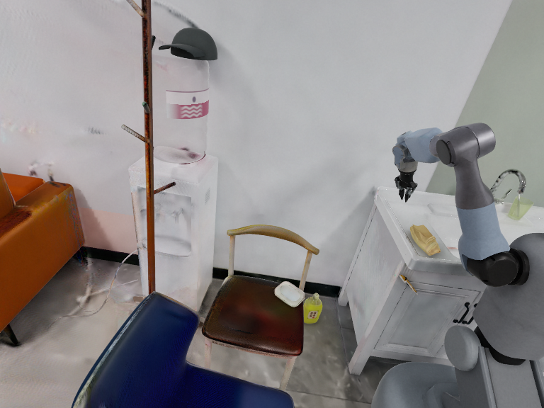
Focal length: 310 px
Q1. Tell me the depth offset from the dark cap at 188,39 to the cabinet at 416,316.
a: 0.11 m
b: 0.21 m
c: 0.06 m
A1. b

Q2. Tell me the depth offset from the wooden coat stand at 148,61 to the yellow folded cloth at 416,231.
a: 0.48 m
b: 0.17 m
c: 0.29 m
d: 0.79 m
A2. c

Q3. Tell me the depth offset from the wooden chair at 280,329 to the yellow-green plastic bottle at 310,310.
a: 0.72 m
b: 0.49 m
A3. b

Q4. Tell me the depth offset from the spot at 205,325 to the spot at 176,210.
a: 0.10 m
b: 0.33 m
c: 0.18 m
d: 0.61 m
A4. c

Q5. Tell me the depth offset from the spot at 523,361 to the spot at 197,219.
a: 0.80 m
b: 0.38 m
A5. b

